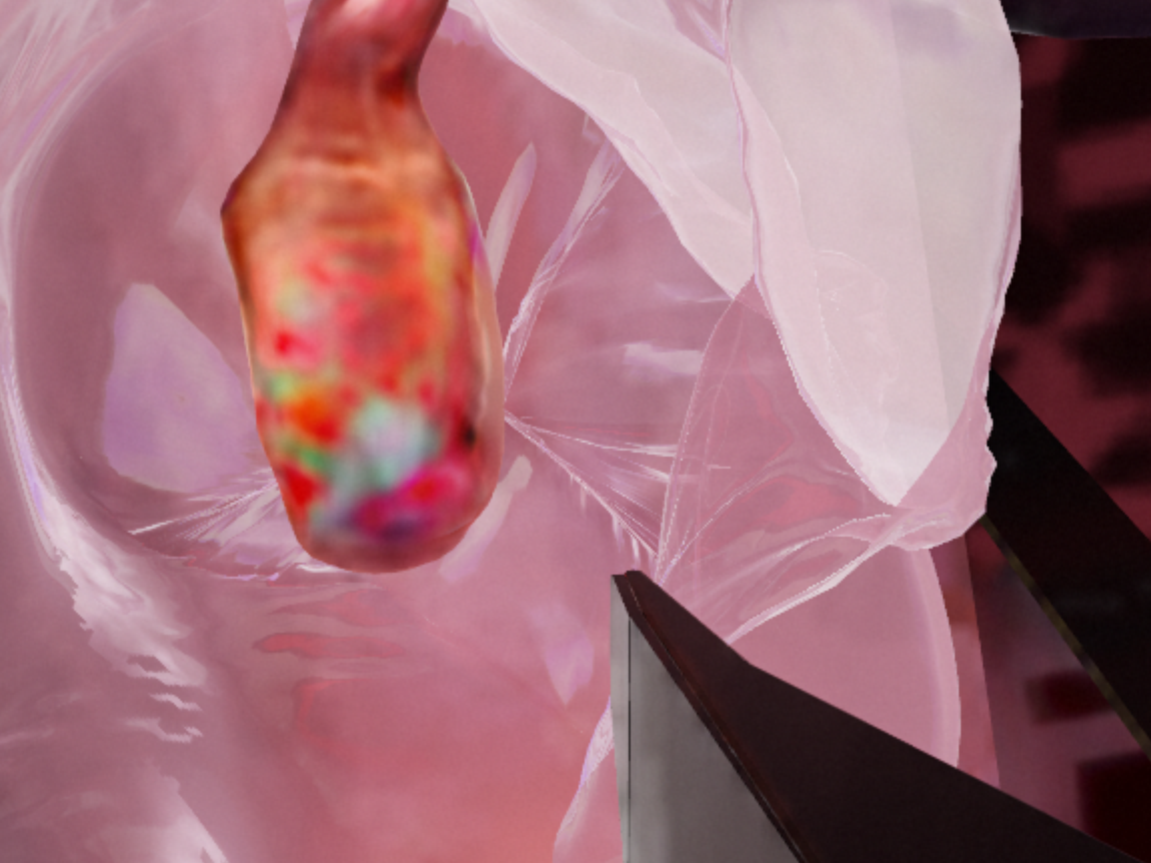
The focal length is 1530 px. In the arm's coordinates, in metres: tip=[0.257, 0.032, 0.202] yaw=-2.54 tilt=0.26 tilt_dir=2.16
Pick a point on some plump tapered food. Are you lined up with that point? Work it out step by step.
Plump tapered food: at (393, 301)
Spot straight below the gripper: (354, 231)
Gap right in the image ≈ 0.007 m
Gap up in the image ≈ -0.013 m
Image right, in the arm's axes = (cos(yaw), sin(yaw)) = (cos(-2.54), sin(-2.54)) = (-0.824, -0.566)
Image up, in the arm's axes = (-sin(yaw), cos(yaw)) = (0.566, -0.824)
Move = gap right × image right + gap up × image up = 0.007 × (-0.824, -0.566) + (-0.013) × (0.566, -0.824) = (-0.013, 0.007) m
Target = tip + move = (0.257, 0.032) + (-0.013, 0.007) = (0.244, 0.039) m
Distance to move = √((-0.013)² + 0.007²) = 0.015 m
Lined up (within 0.02 m)? 0.015 < 0.02, so yes
